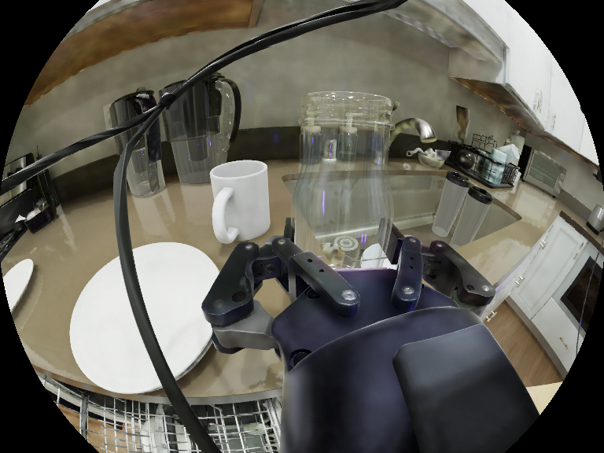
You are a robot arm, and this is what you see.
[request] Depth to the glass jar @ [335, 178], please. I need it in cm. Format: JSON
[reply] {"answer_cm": 10.9}
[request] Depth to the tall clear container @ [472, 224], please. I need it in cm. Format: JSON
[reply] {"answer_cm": 52.0}
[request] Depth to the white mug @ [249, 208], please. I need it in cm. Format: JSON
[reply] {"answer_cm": 27.2}
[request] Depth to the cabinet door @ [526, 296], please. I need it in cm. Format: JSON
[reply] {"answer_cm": 86.4}
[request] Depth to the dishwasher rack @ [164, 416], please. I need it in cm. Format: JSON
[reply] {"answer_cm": 24.0}
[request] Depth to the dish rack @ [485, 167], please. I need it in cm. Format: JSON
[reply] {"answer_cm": 60.9}
